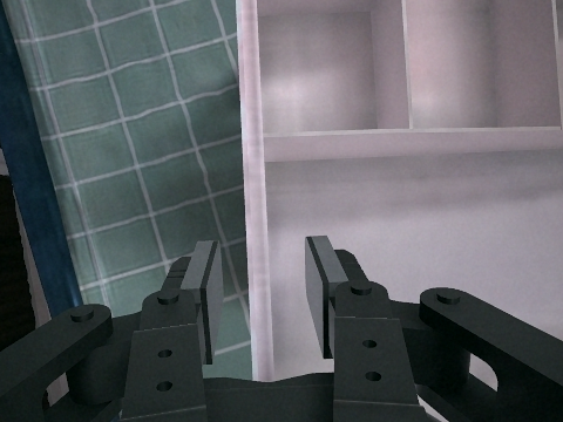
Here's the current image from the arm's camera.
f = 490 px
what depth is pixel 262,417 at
0.076 m
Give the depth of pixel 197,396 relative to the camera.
0.072 m
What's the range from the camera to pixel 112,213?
0.366 m
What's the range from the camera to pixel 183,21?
0.377 m
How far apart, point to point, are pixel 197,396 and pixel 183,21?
0.359 m
